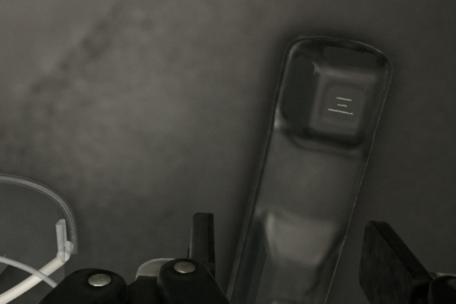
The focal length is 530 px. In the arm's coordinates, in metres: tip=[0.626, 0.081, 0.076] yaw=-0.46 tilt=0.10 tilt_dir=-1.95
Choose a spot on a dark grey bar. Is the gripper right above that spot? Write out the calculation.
Dark grey bar: pixel (296, 169)
Going straight down, the gripper lands at: (258, 140)
Offset right in the image ≈ 0.015 m
Offset up in the image ≈ -0.004 m
Image right, in the arm's axes = (cos(yaw), sin(yaw)) = (cos(-0.46), sin(-0.46)) = (0.896, -0.444)
Image up, in the arm's axes = (-sin(yaw), cos(yaw)) = (0.444, 0.896)
Move = offset right × image right + offset up × image up = 0.015 × (0.896, -0.444) + (-0.004) × (0.444, 0.896) = (0.012, -0.010) m
Target = tip + move = (0.626, 0.081) + (0.012, -0.010) = (0.638, 0.071) m
Distance to move = √(0.012² + (-0.010)²) = 0.016 m
Lined up (within 0.02 m)? 0.016 < 0.02, so yes
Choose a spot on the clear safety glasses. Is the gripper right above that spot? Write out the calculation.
Clear safety glasses: pixel (30, 233)
Going straight down, the gripper lands at: (258, 140)
Offset right in the image ≈ -0.101 m
Offset up in the image ≈ -0.039 m
Image right, in the arm's axes = (cos(yaw), sin(yaw)) = (cos(-0.46), sin(-0.46)) = (0.896, -0.444)
Image up, in the arm's axes = (-sin(yaw), cos(yaw)) = (0.444, 0.896)
Move = offset right × image right + offset up × image up = -0.101 × (0.896, -0.444) + (-0.039) × (0.444, 0.896) = (-0.108, 0.010) m
Target = tip + move = (0.626, 0.081) + (-0.108, 0.010) = (0.518, 0.091) m
Distance to move = √((-0.108)² + 0.010²) = 0.108 m
Lined up (within 0.02 m)? 0.108 ≥ 0.02, so no
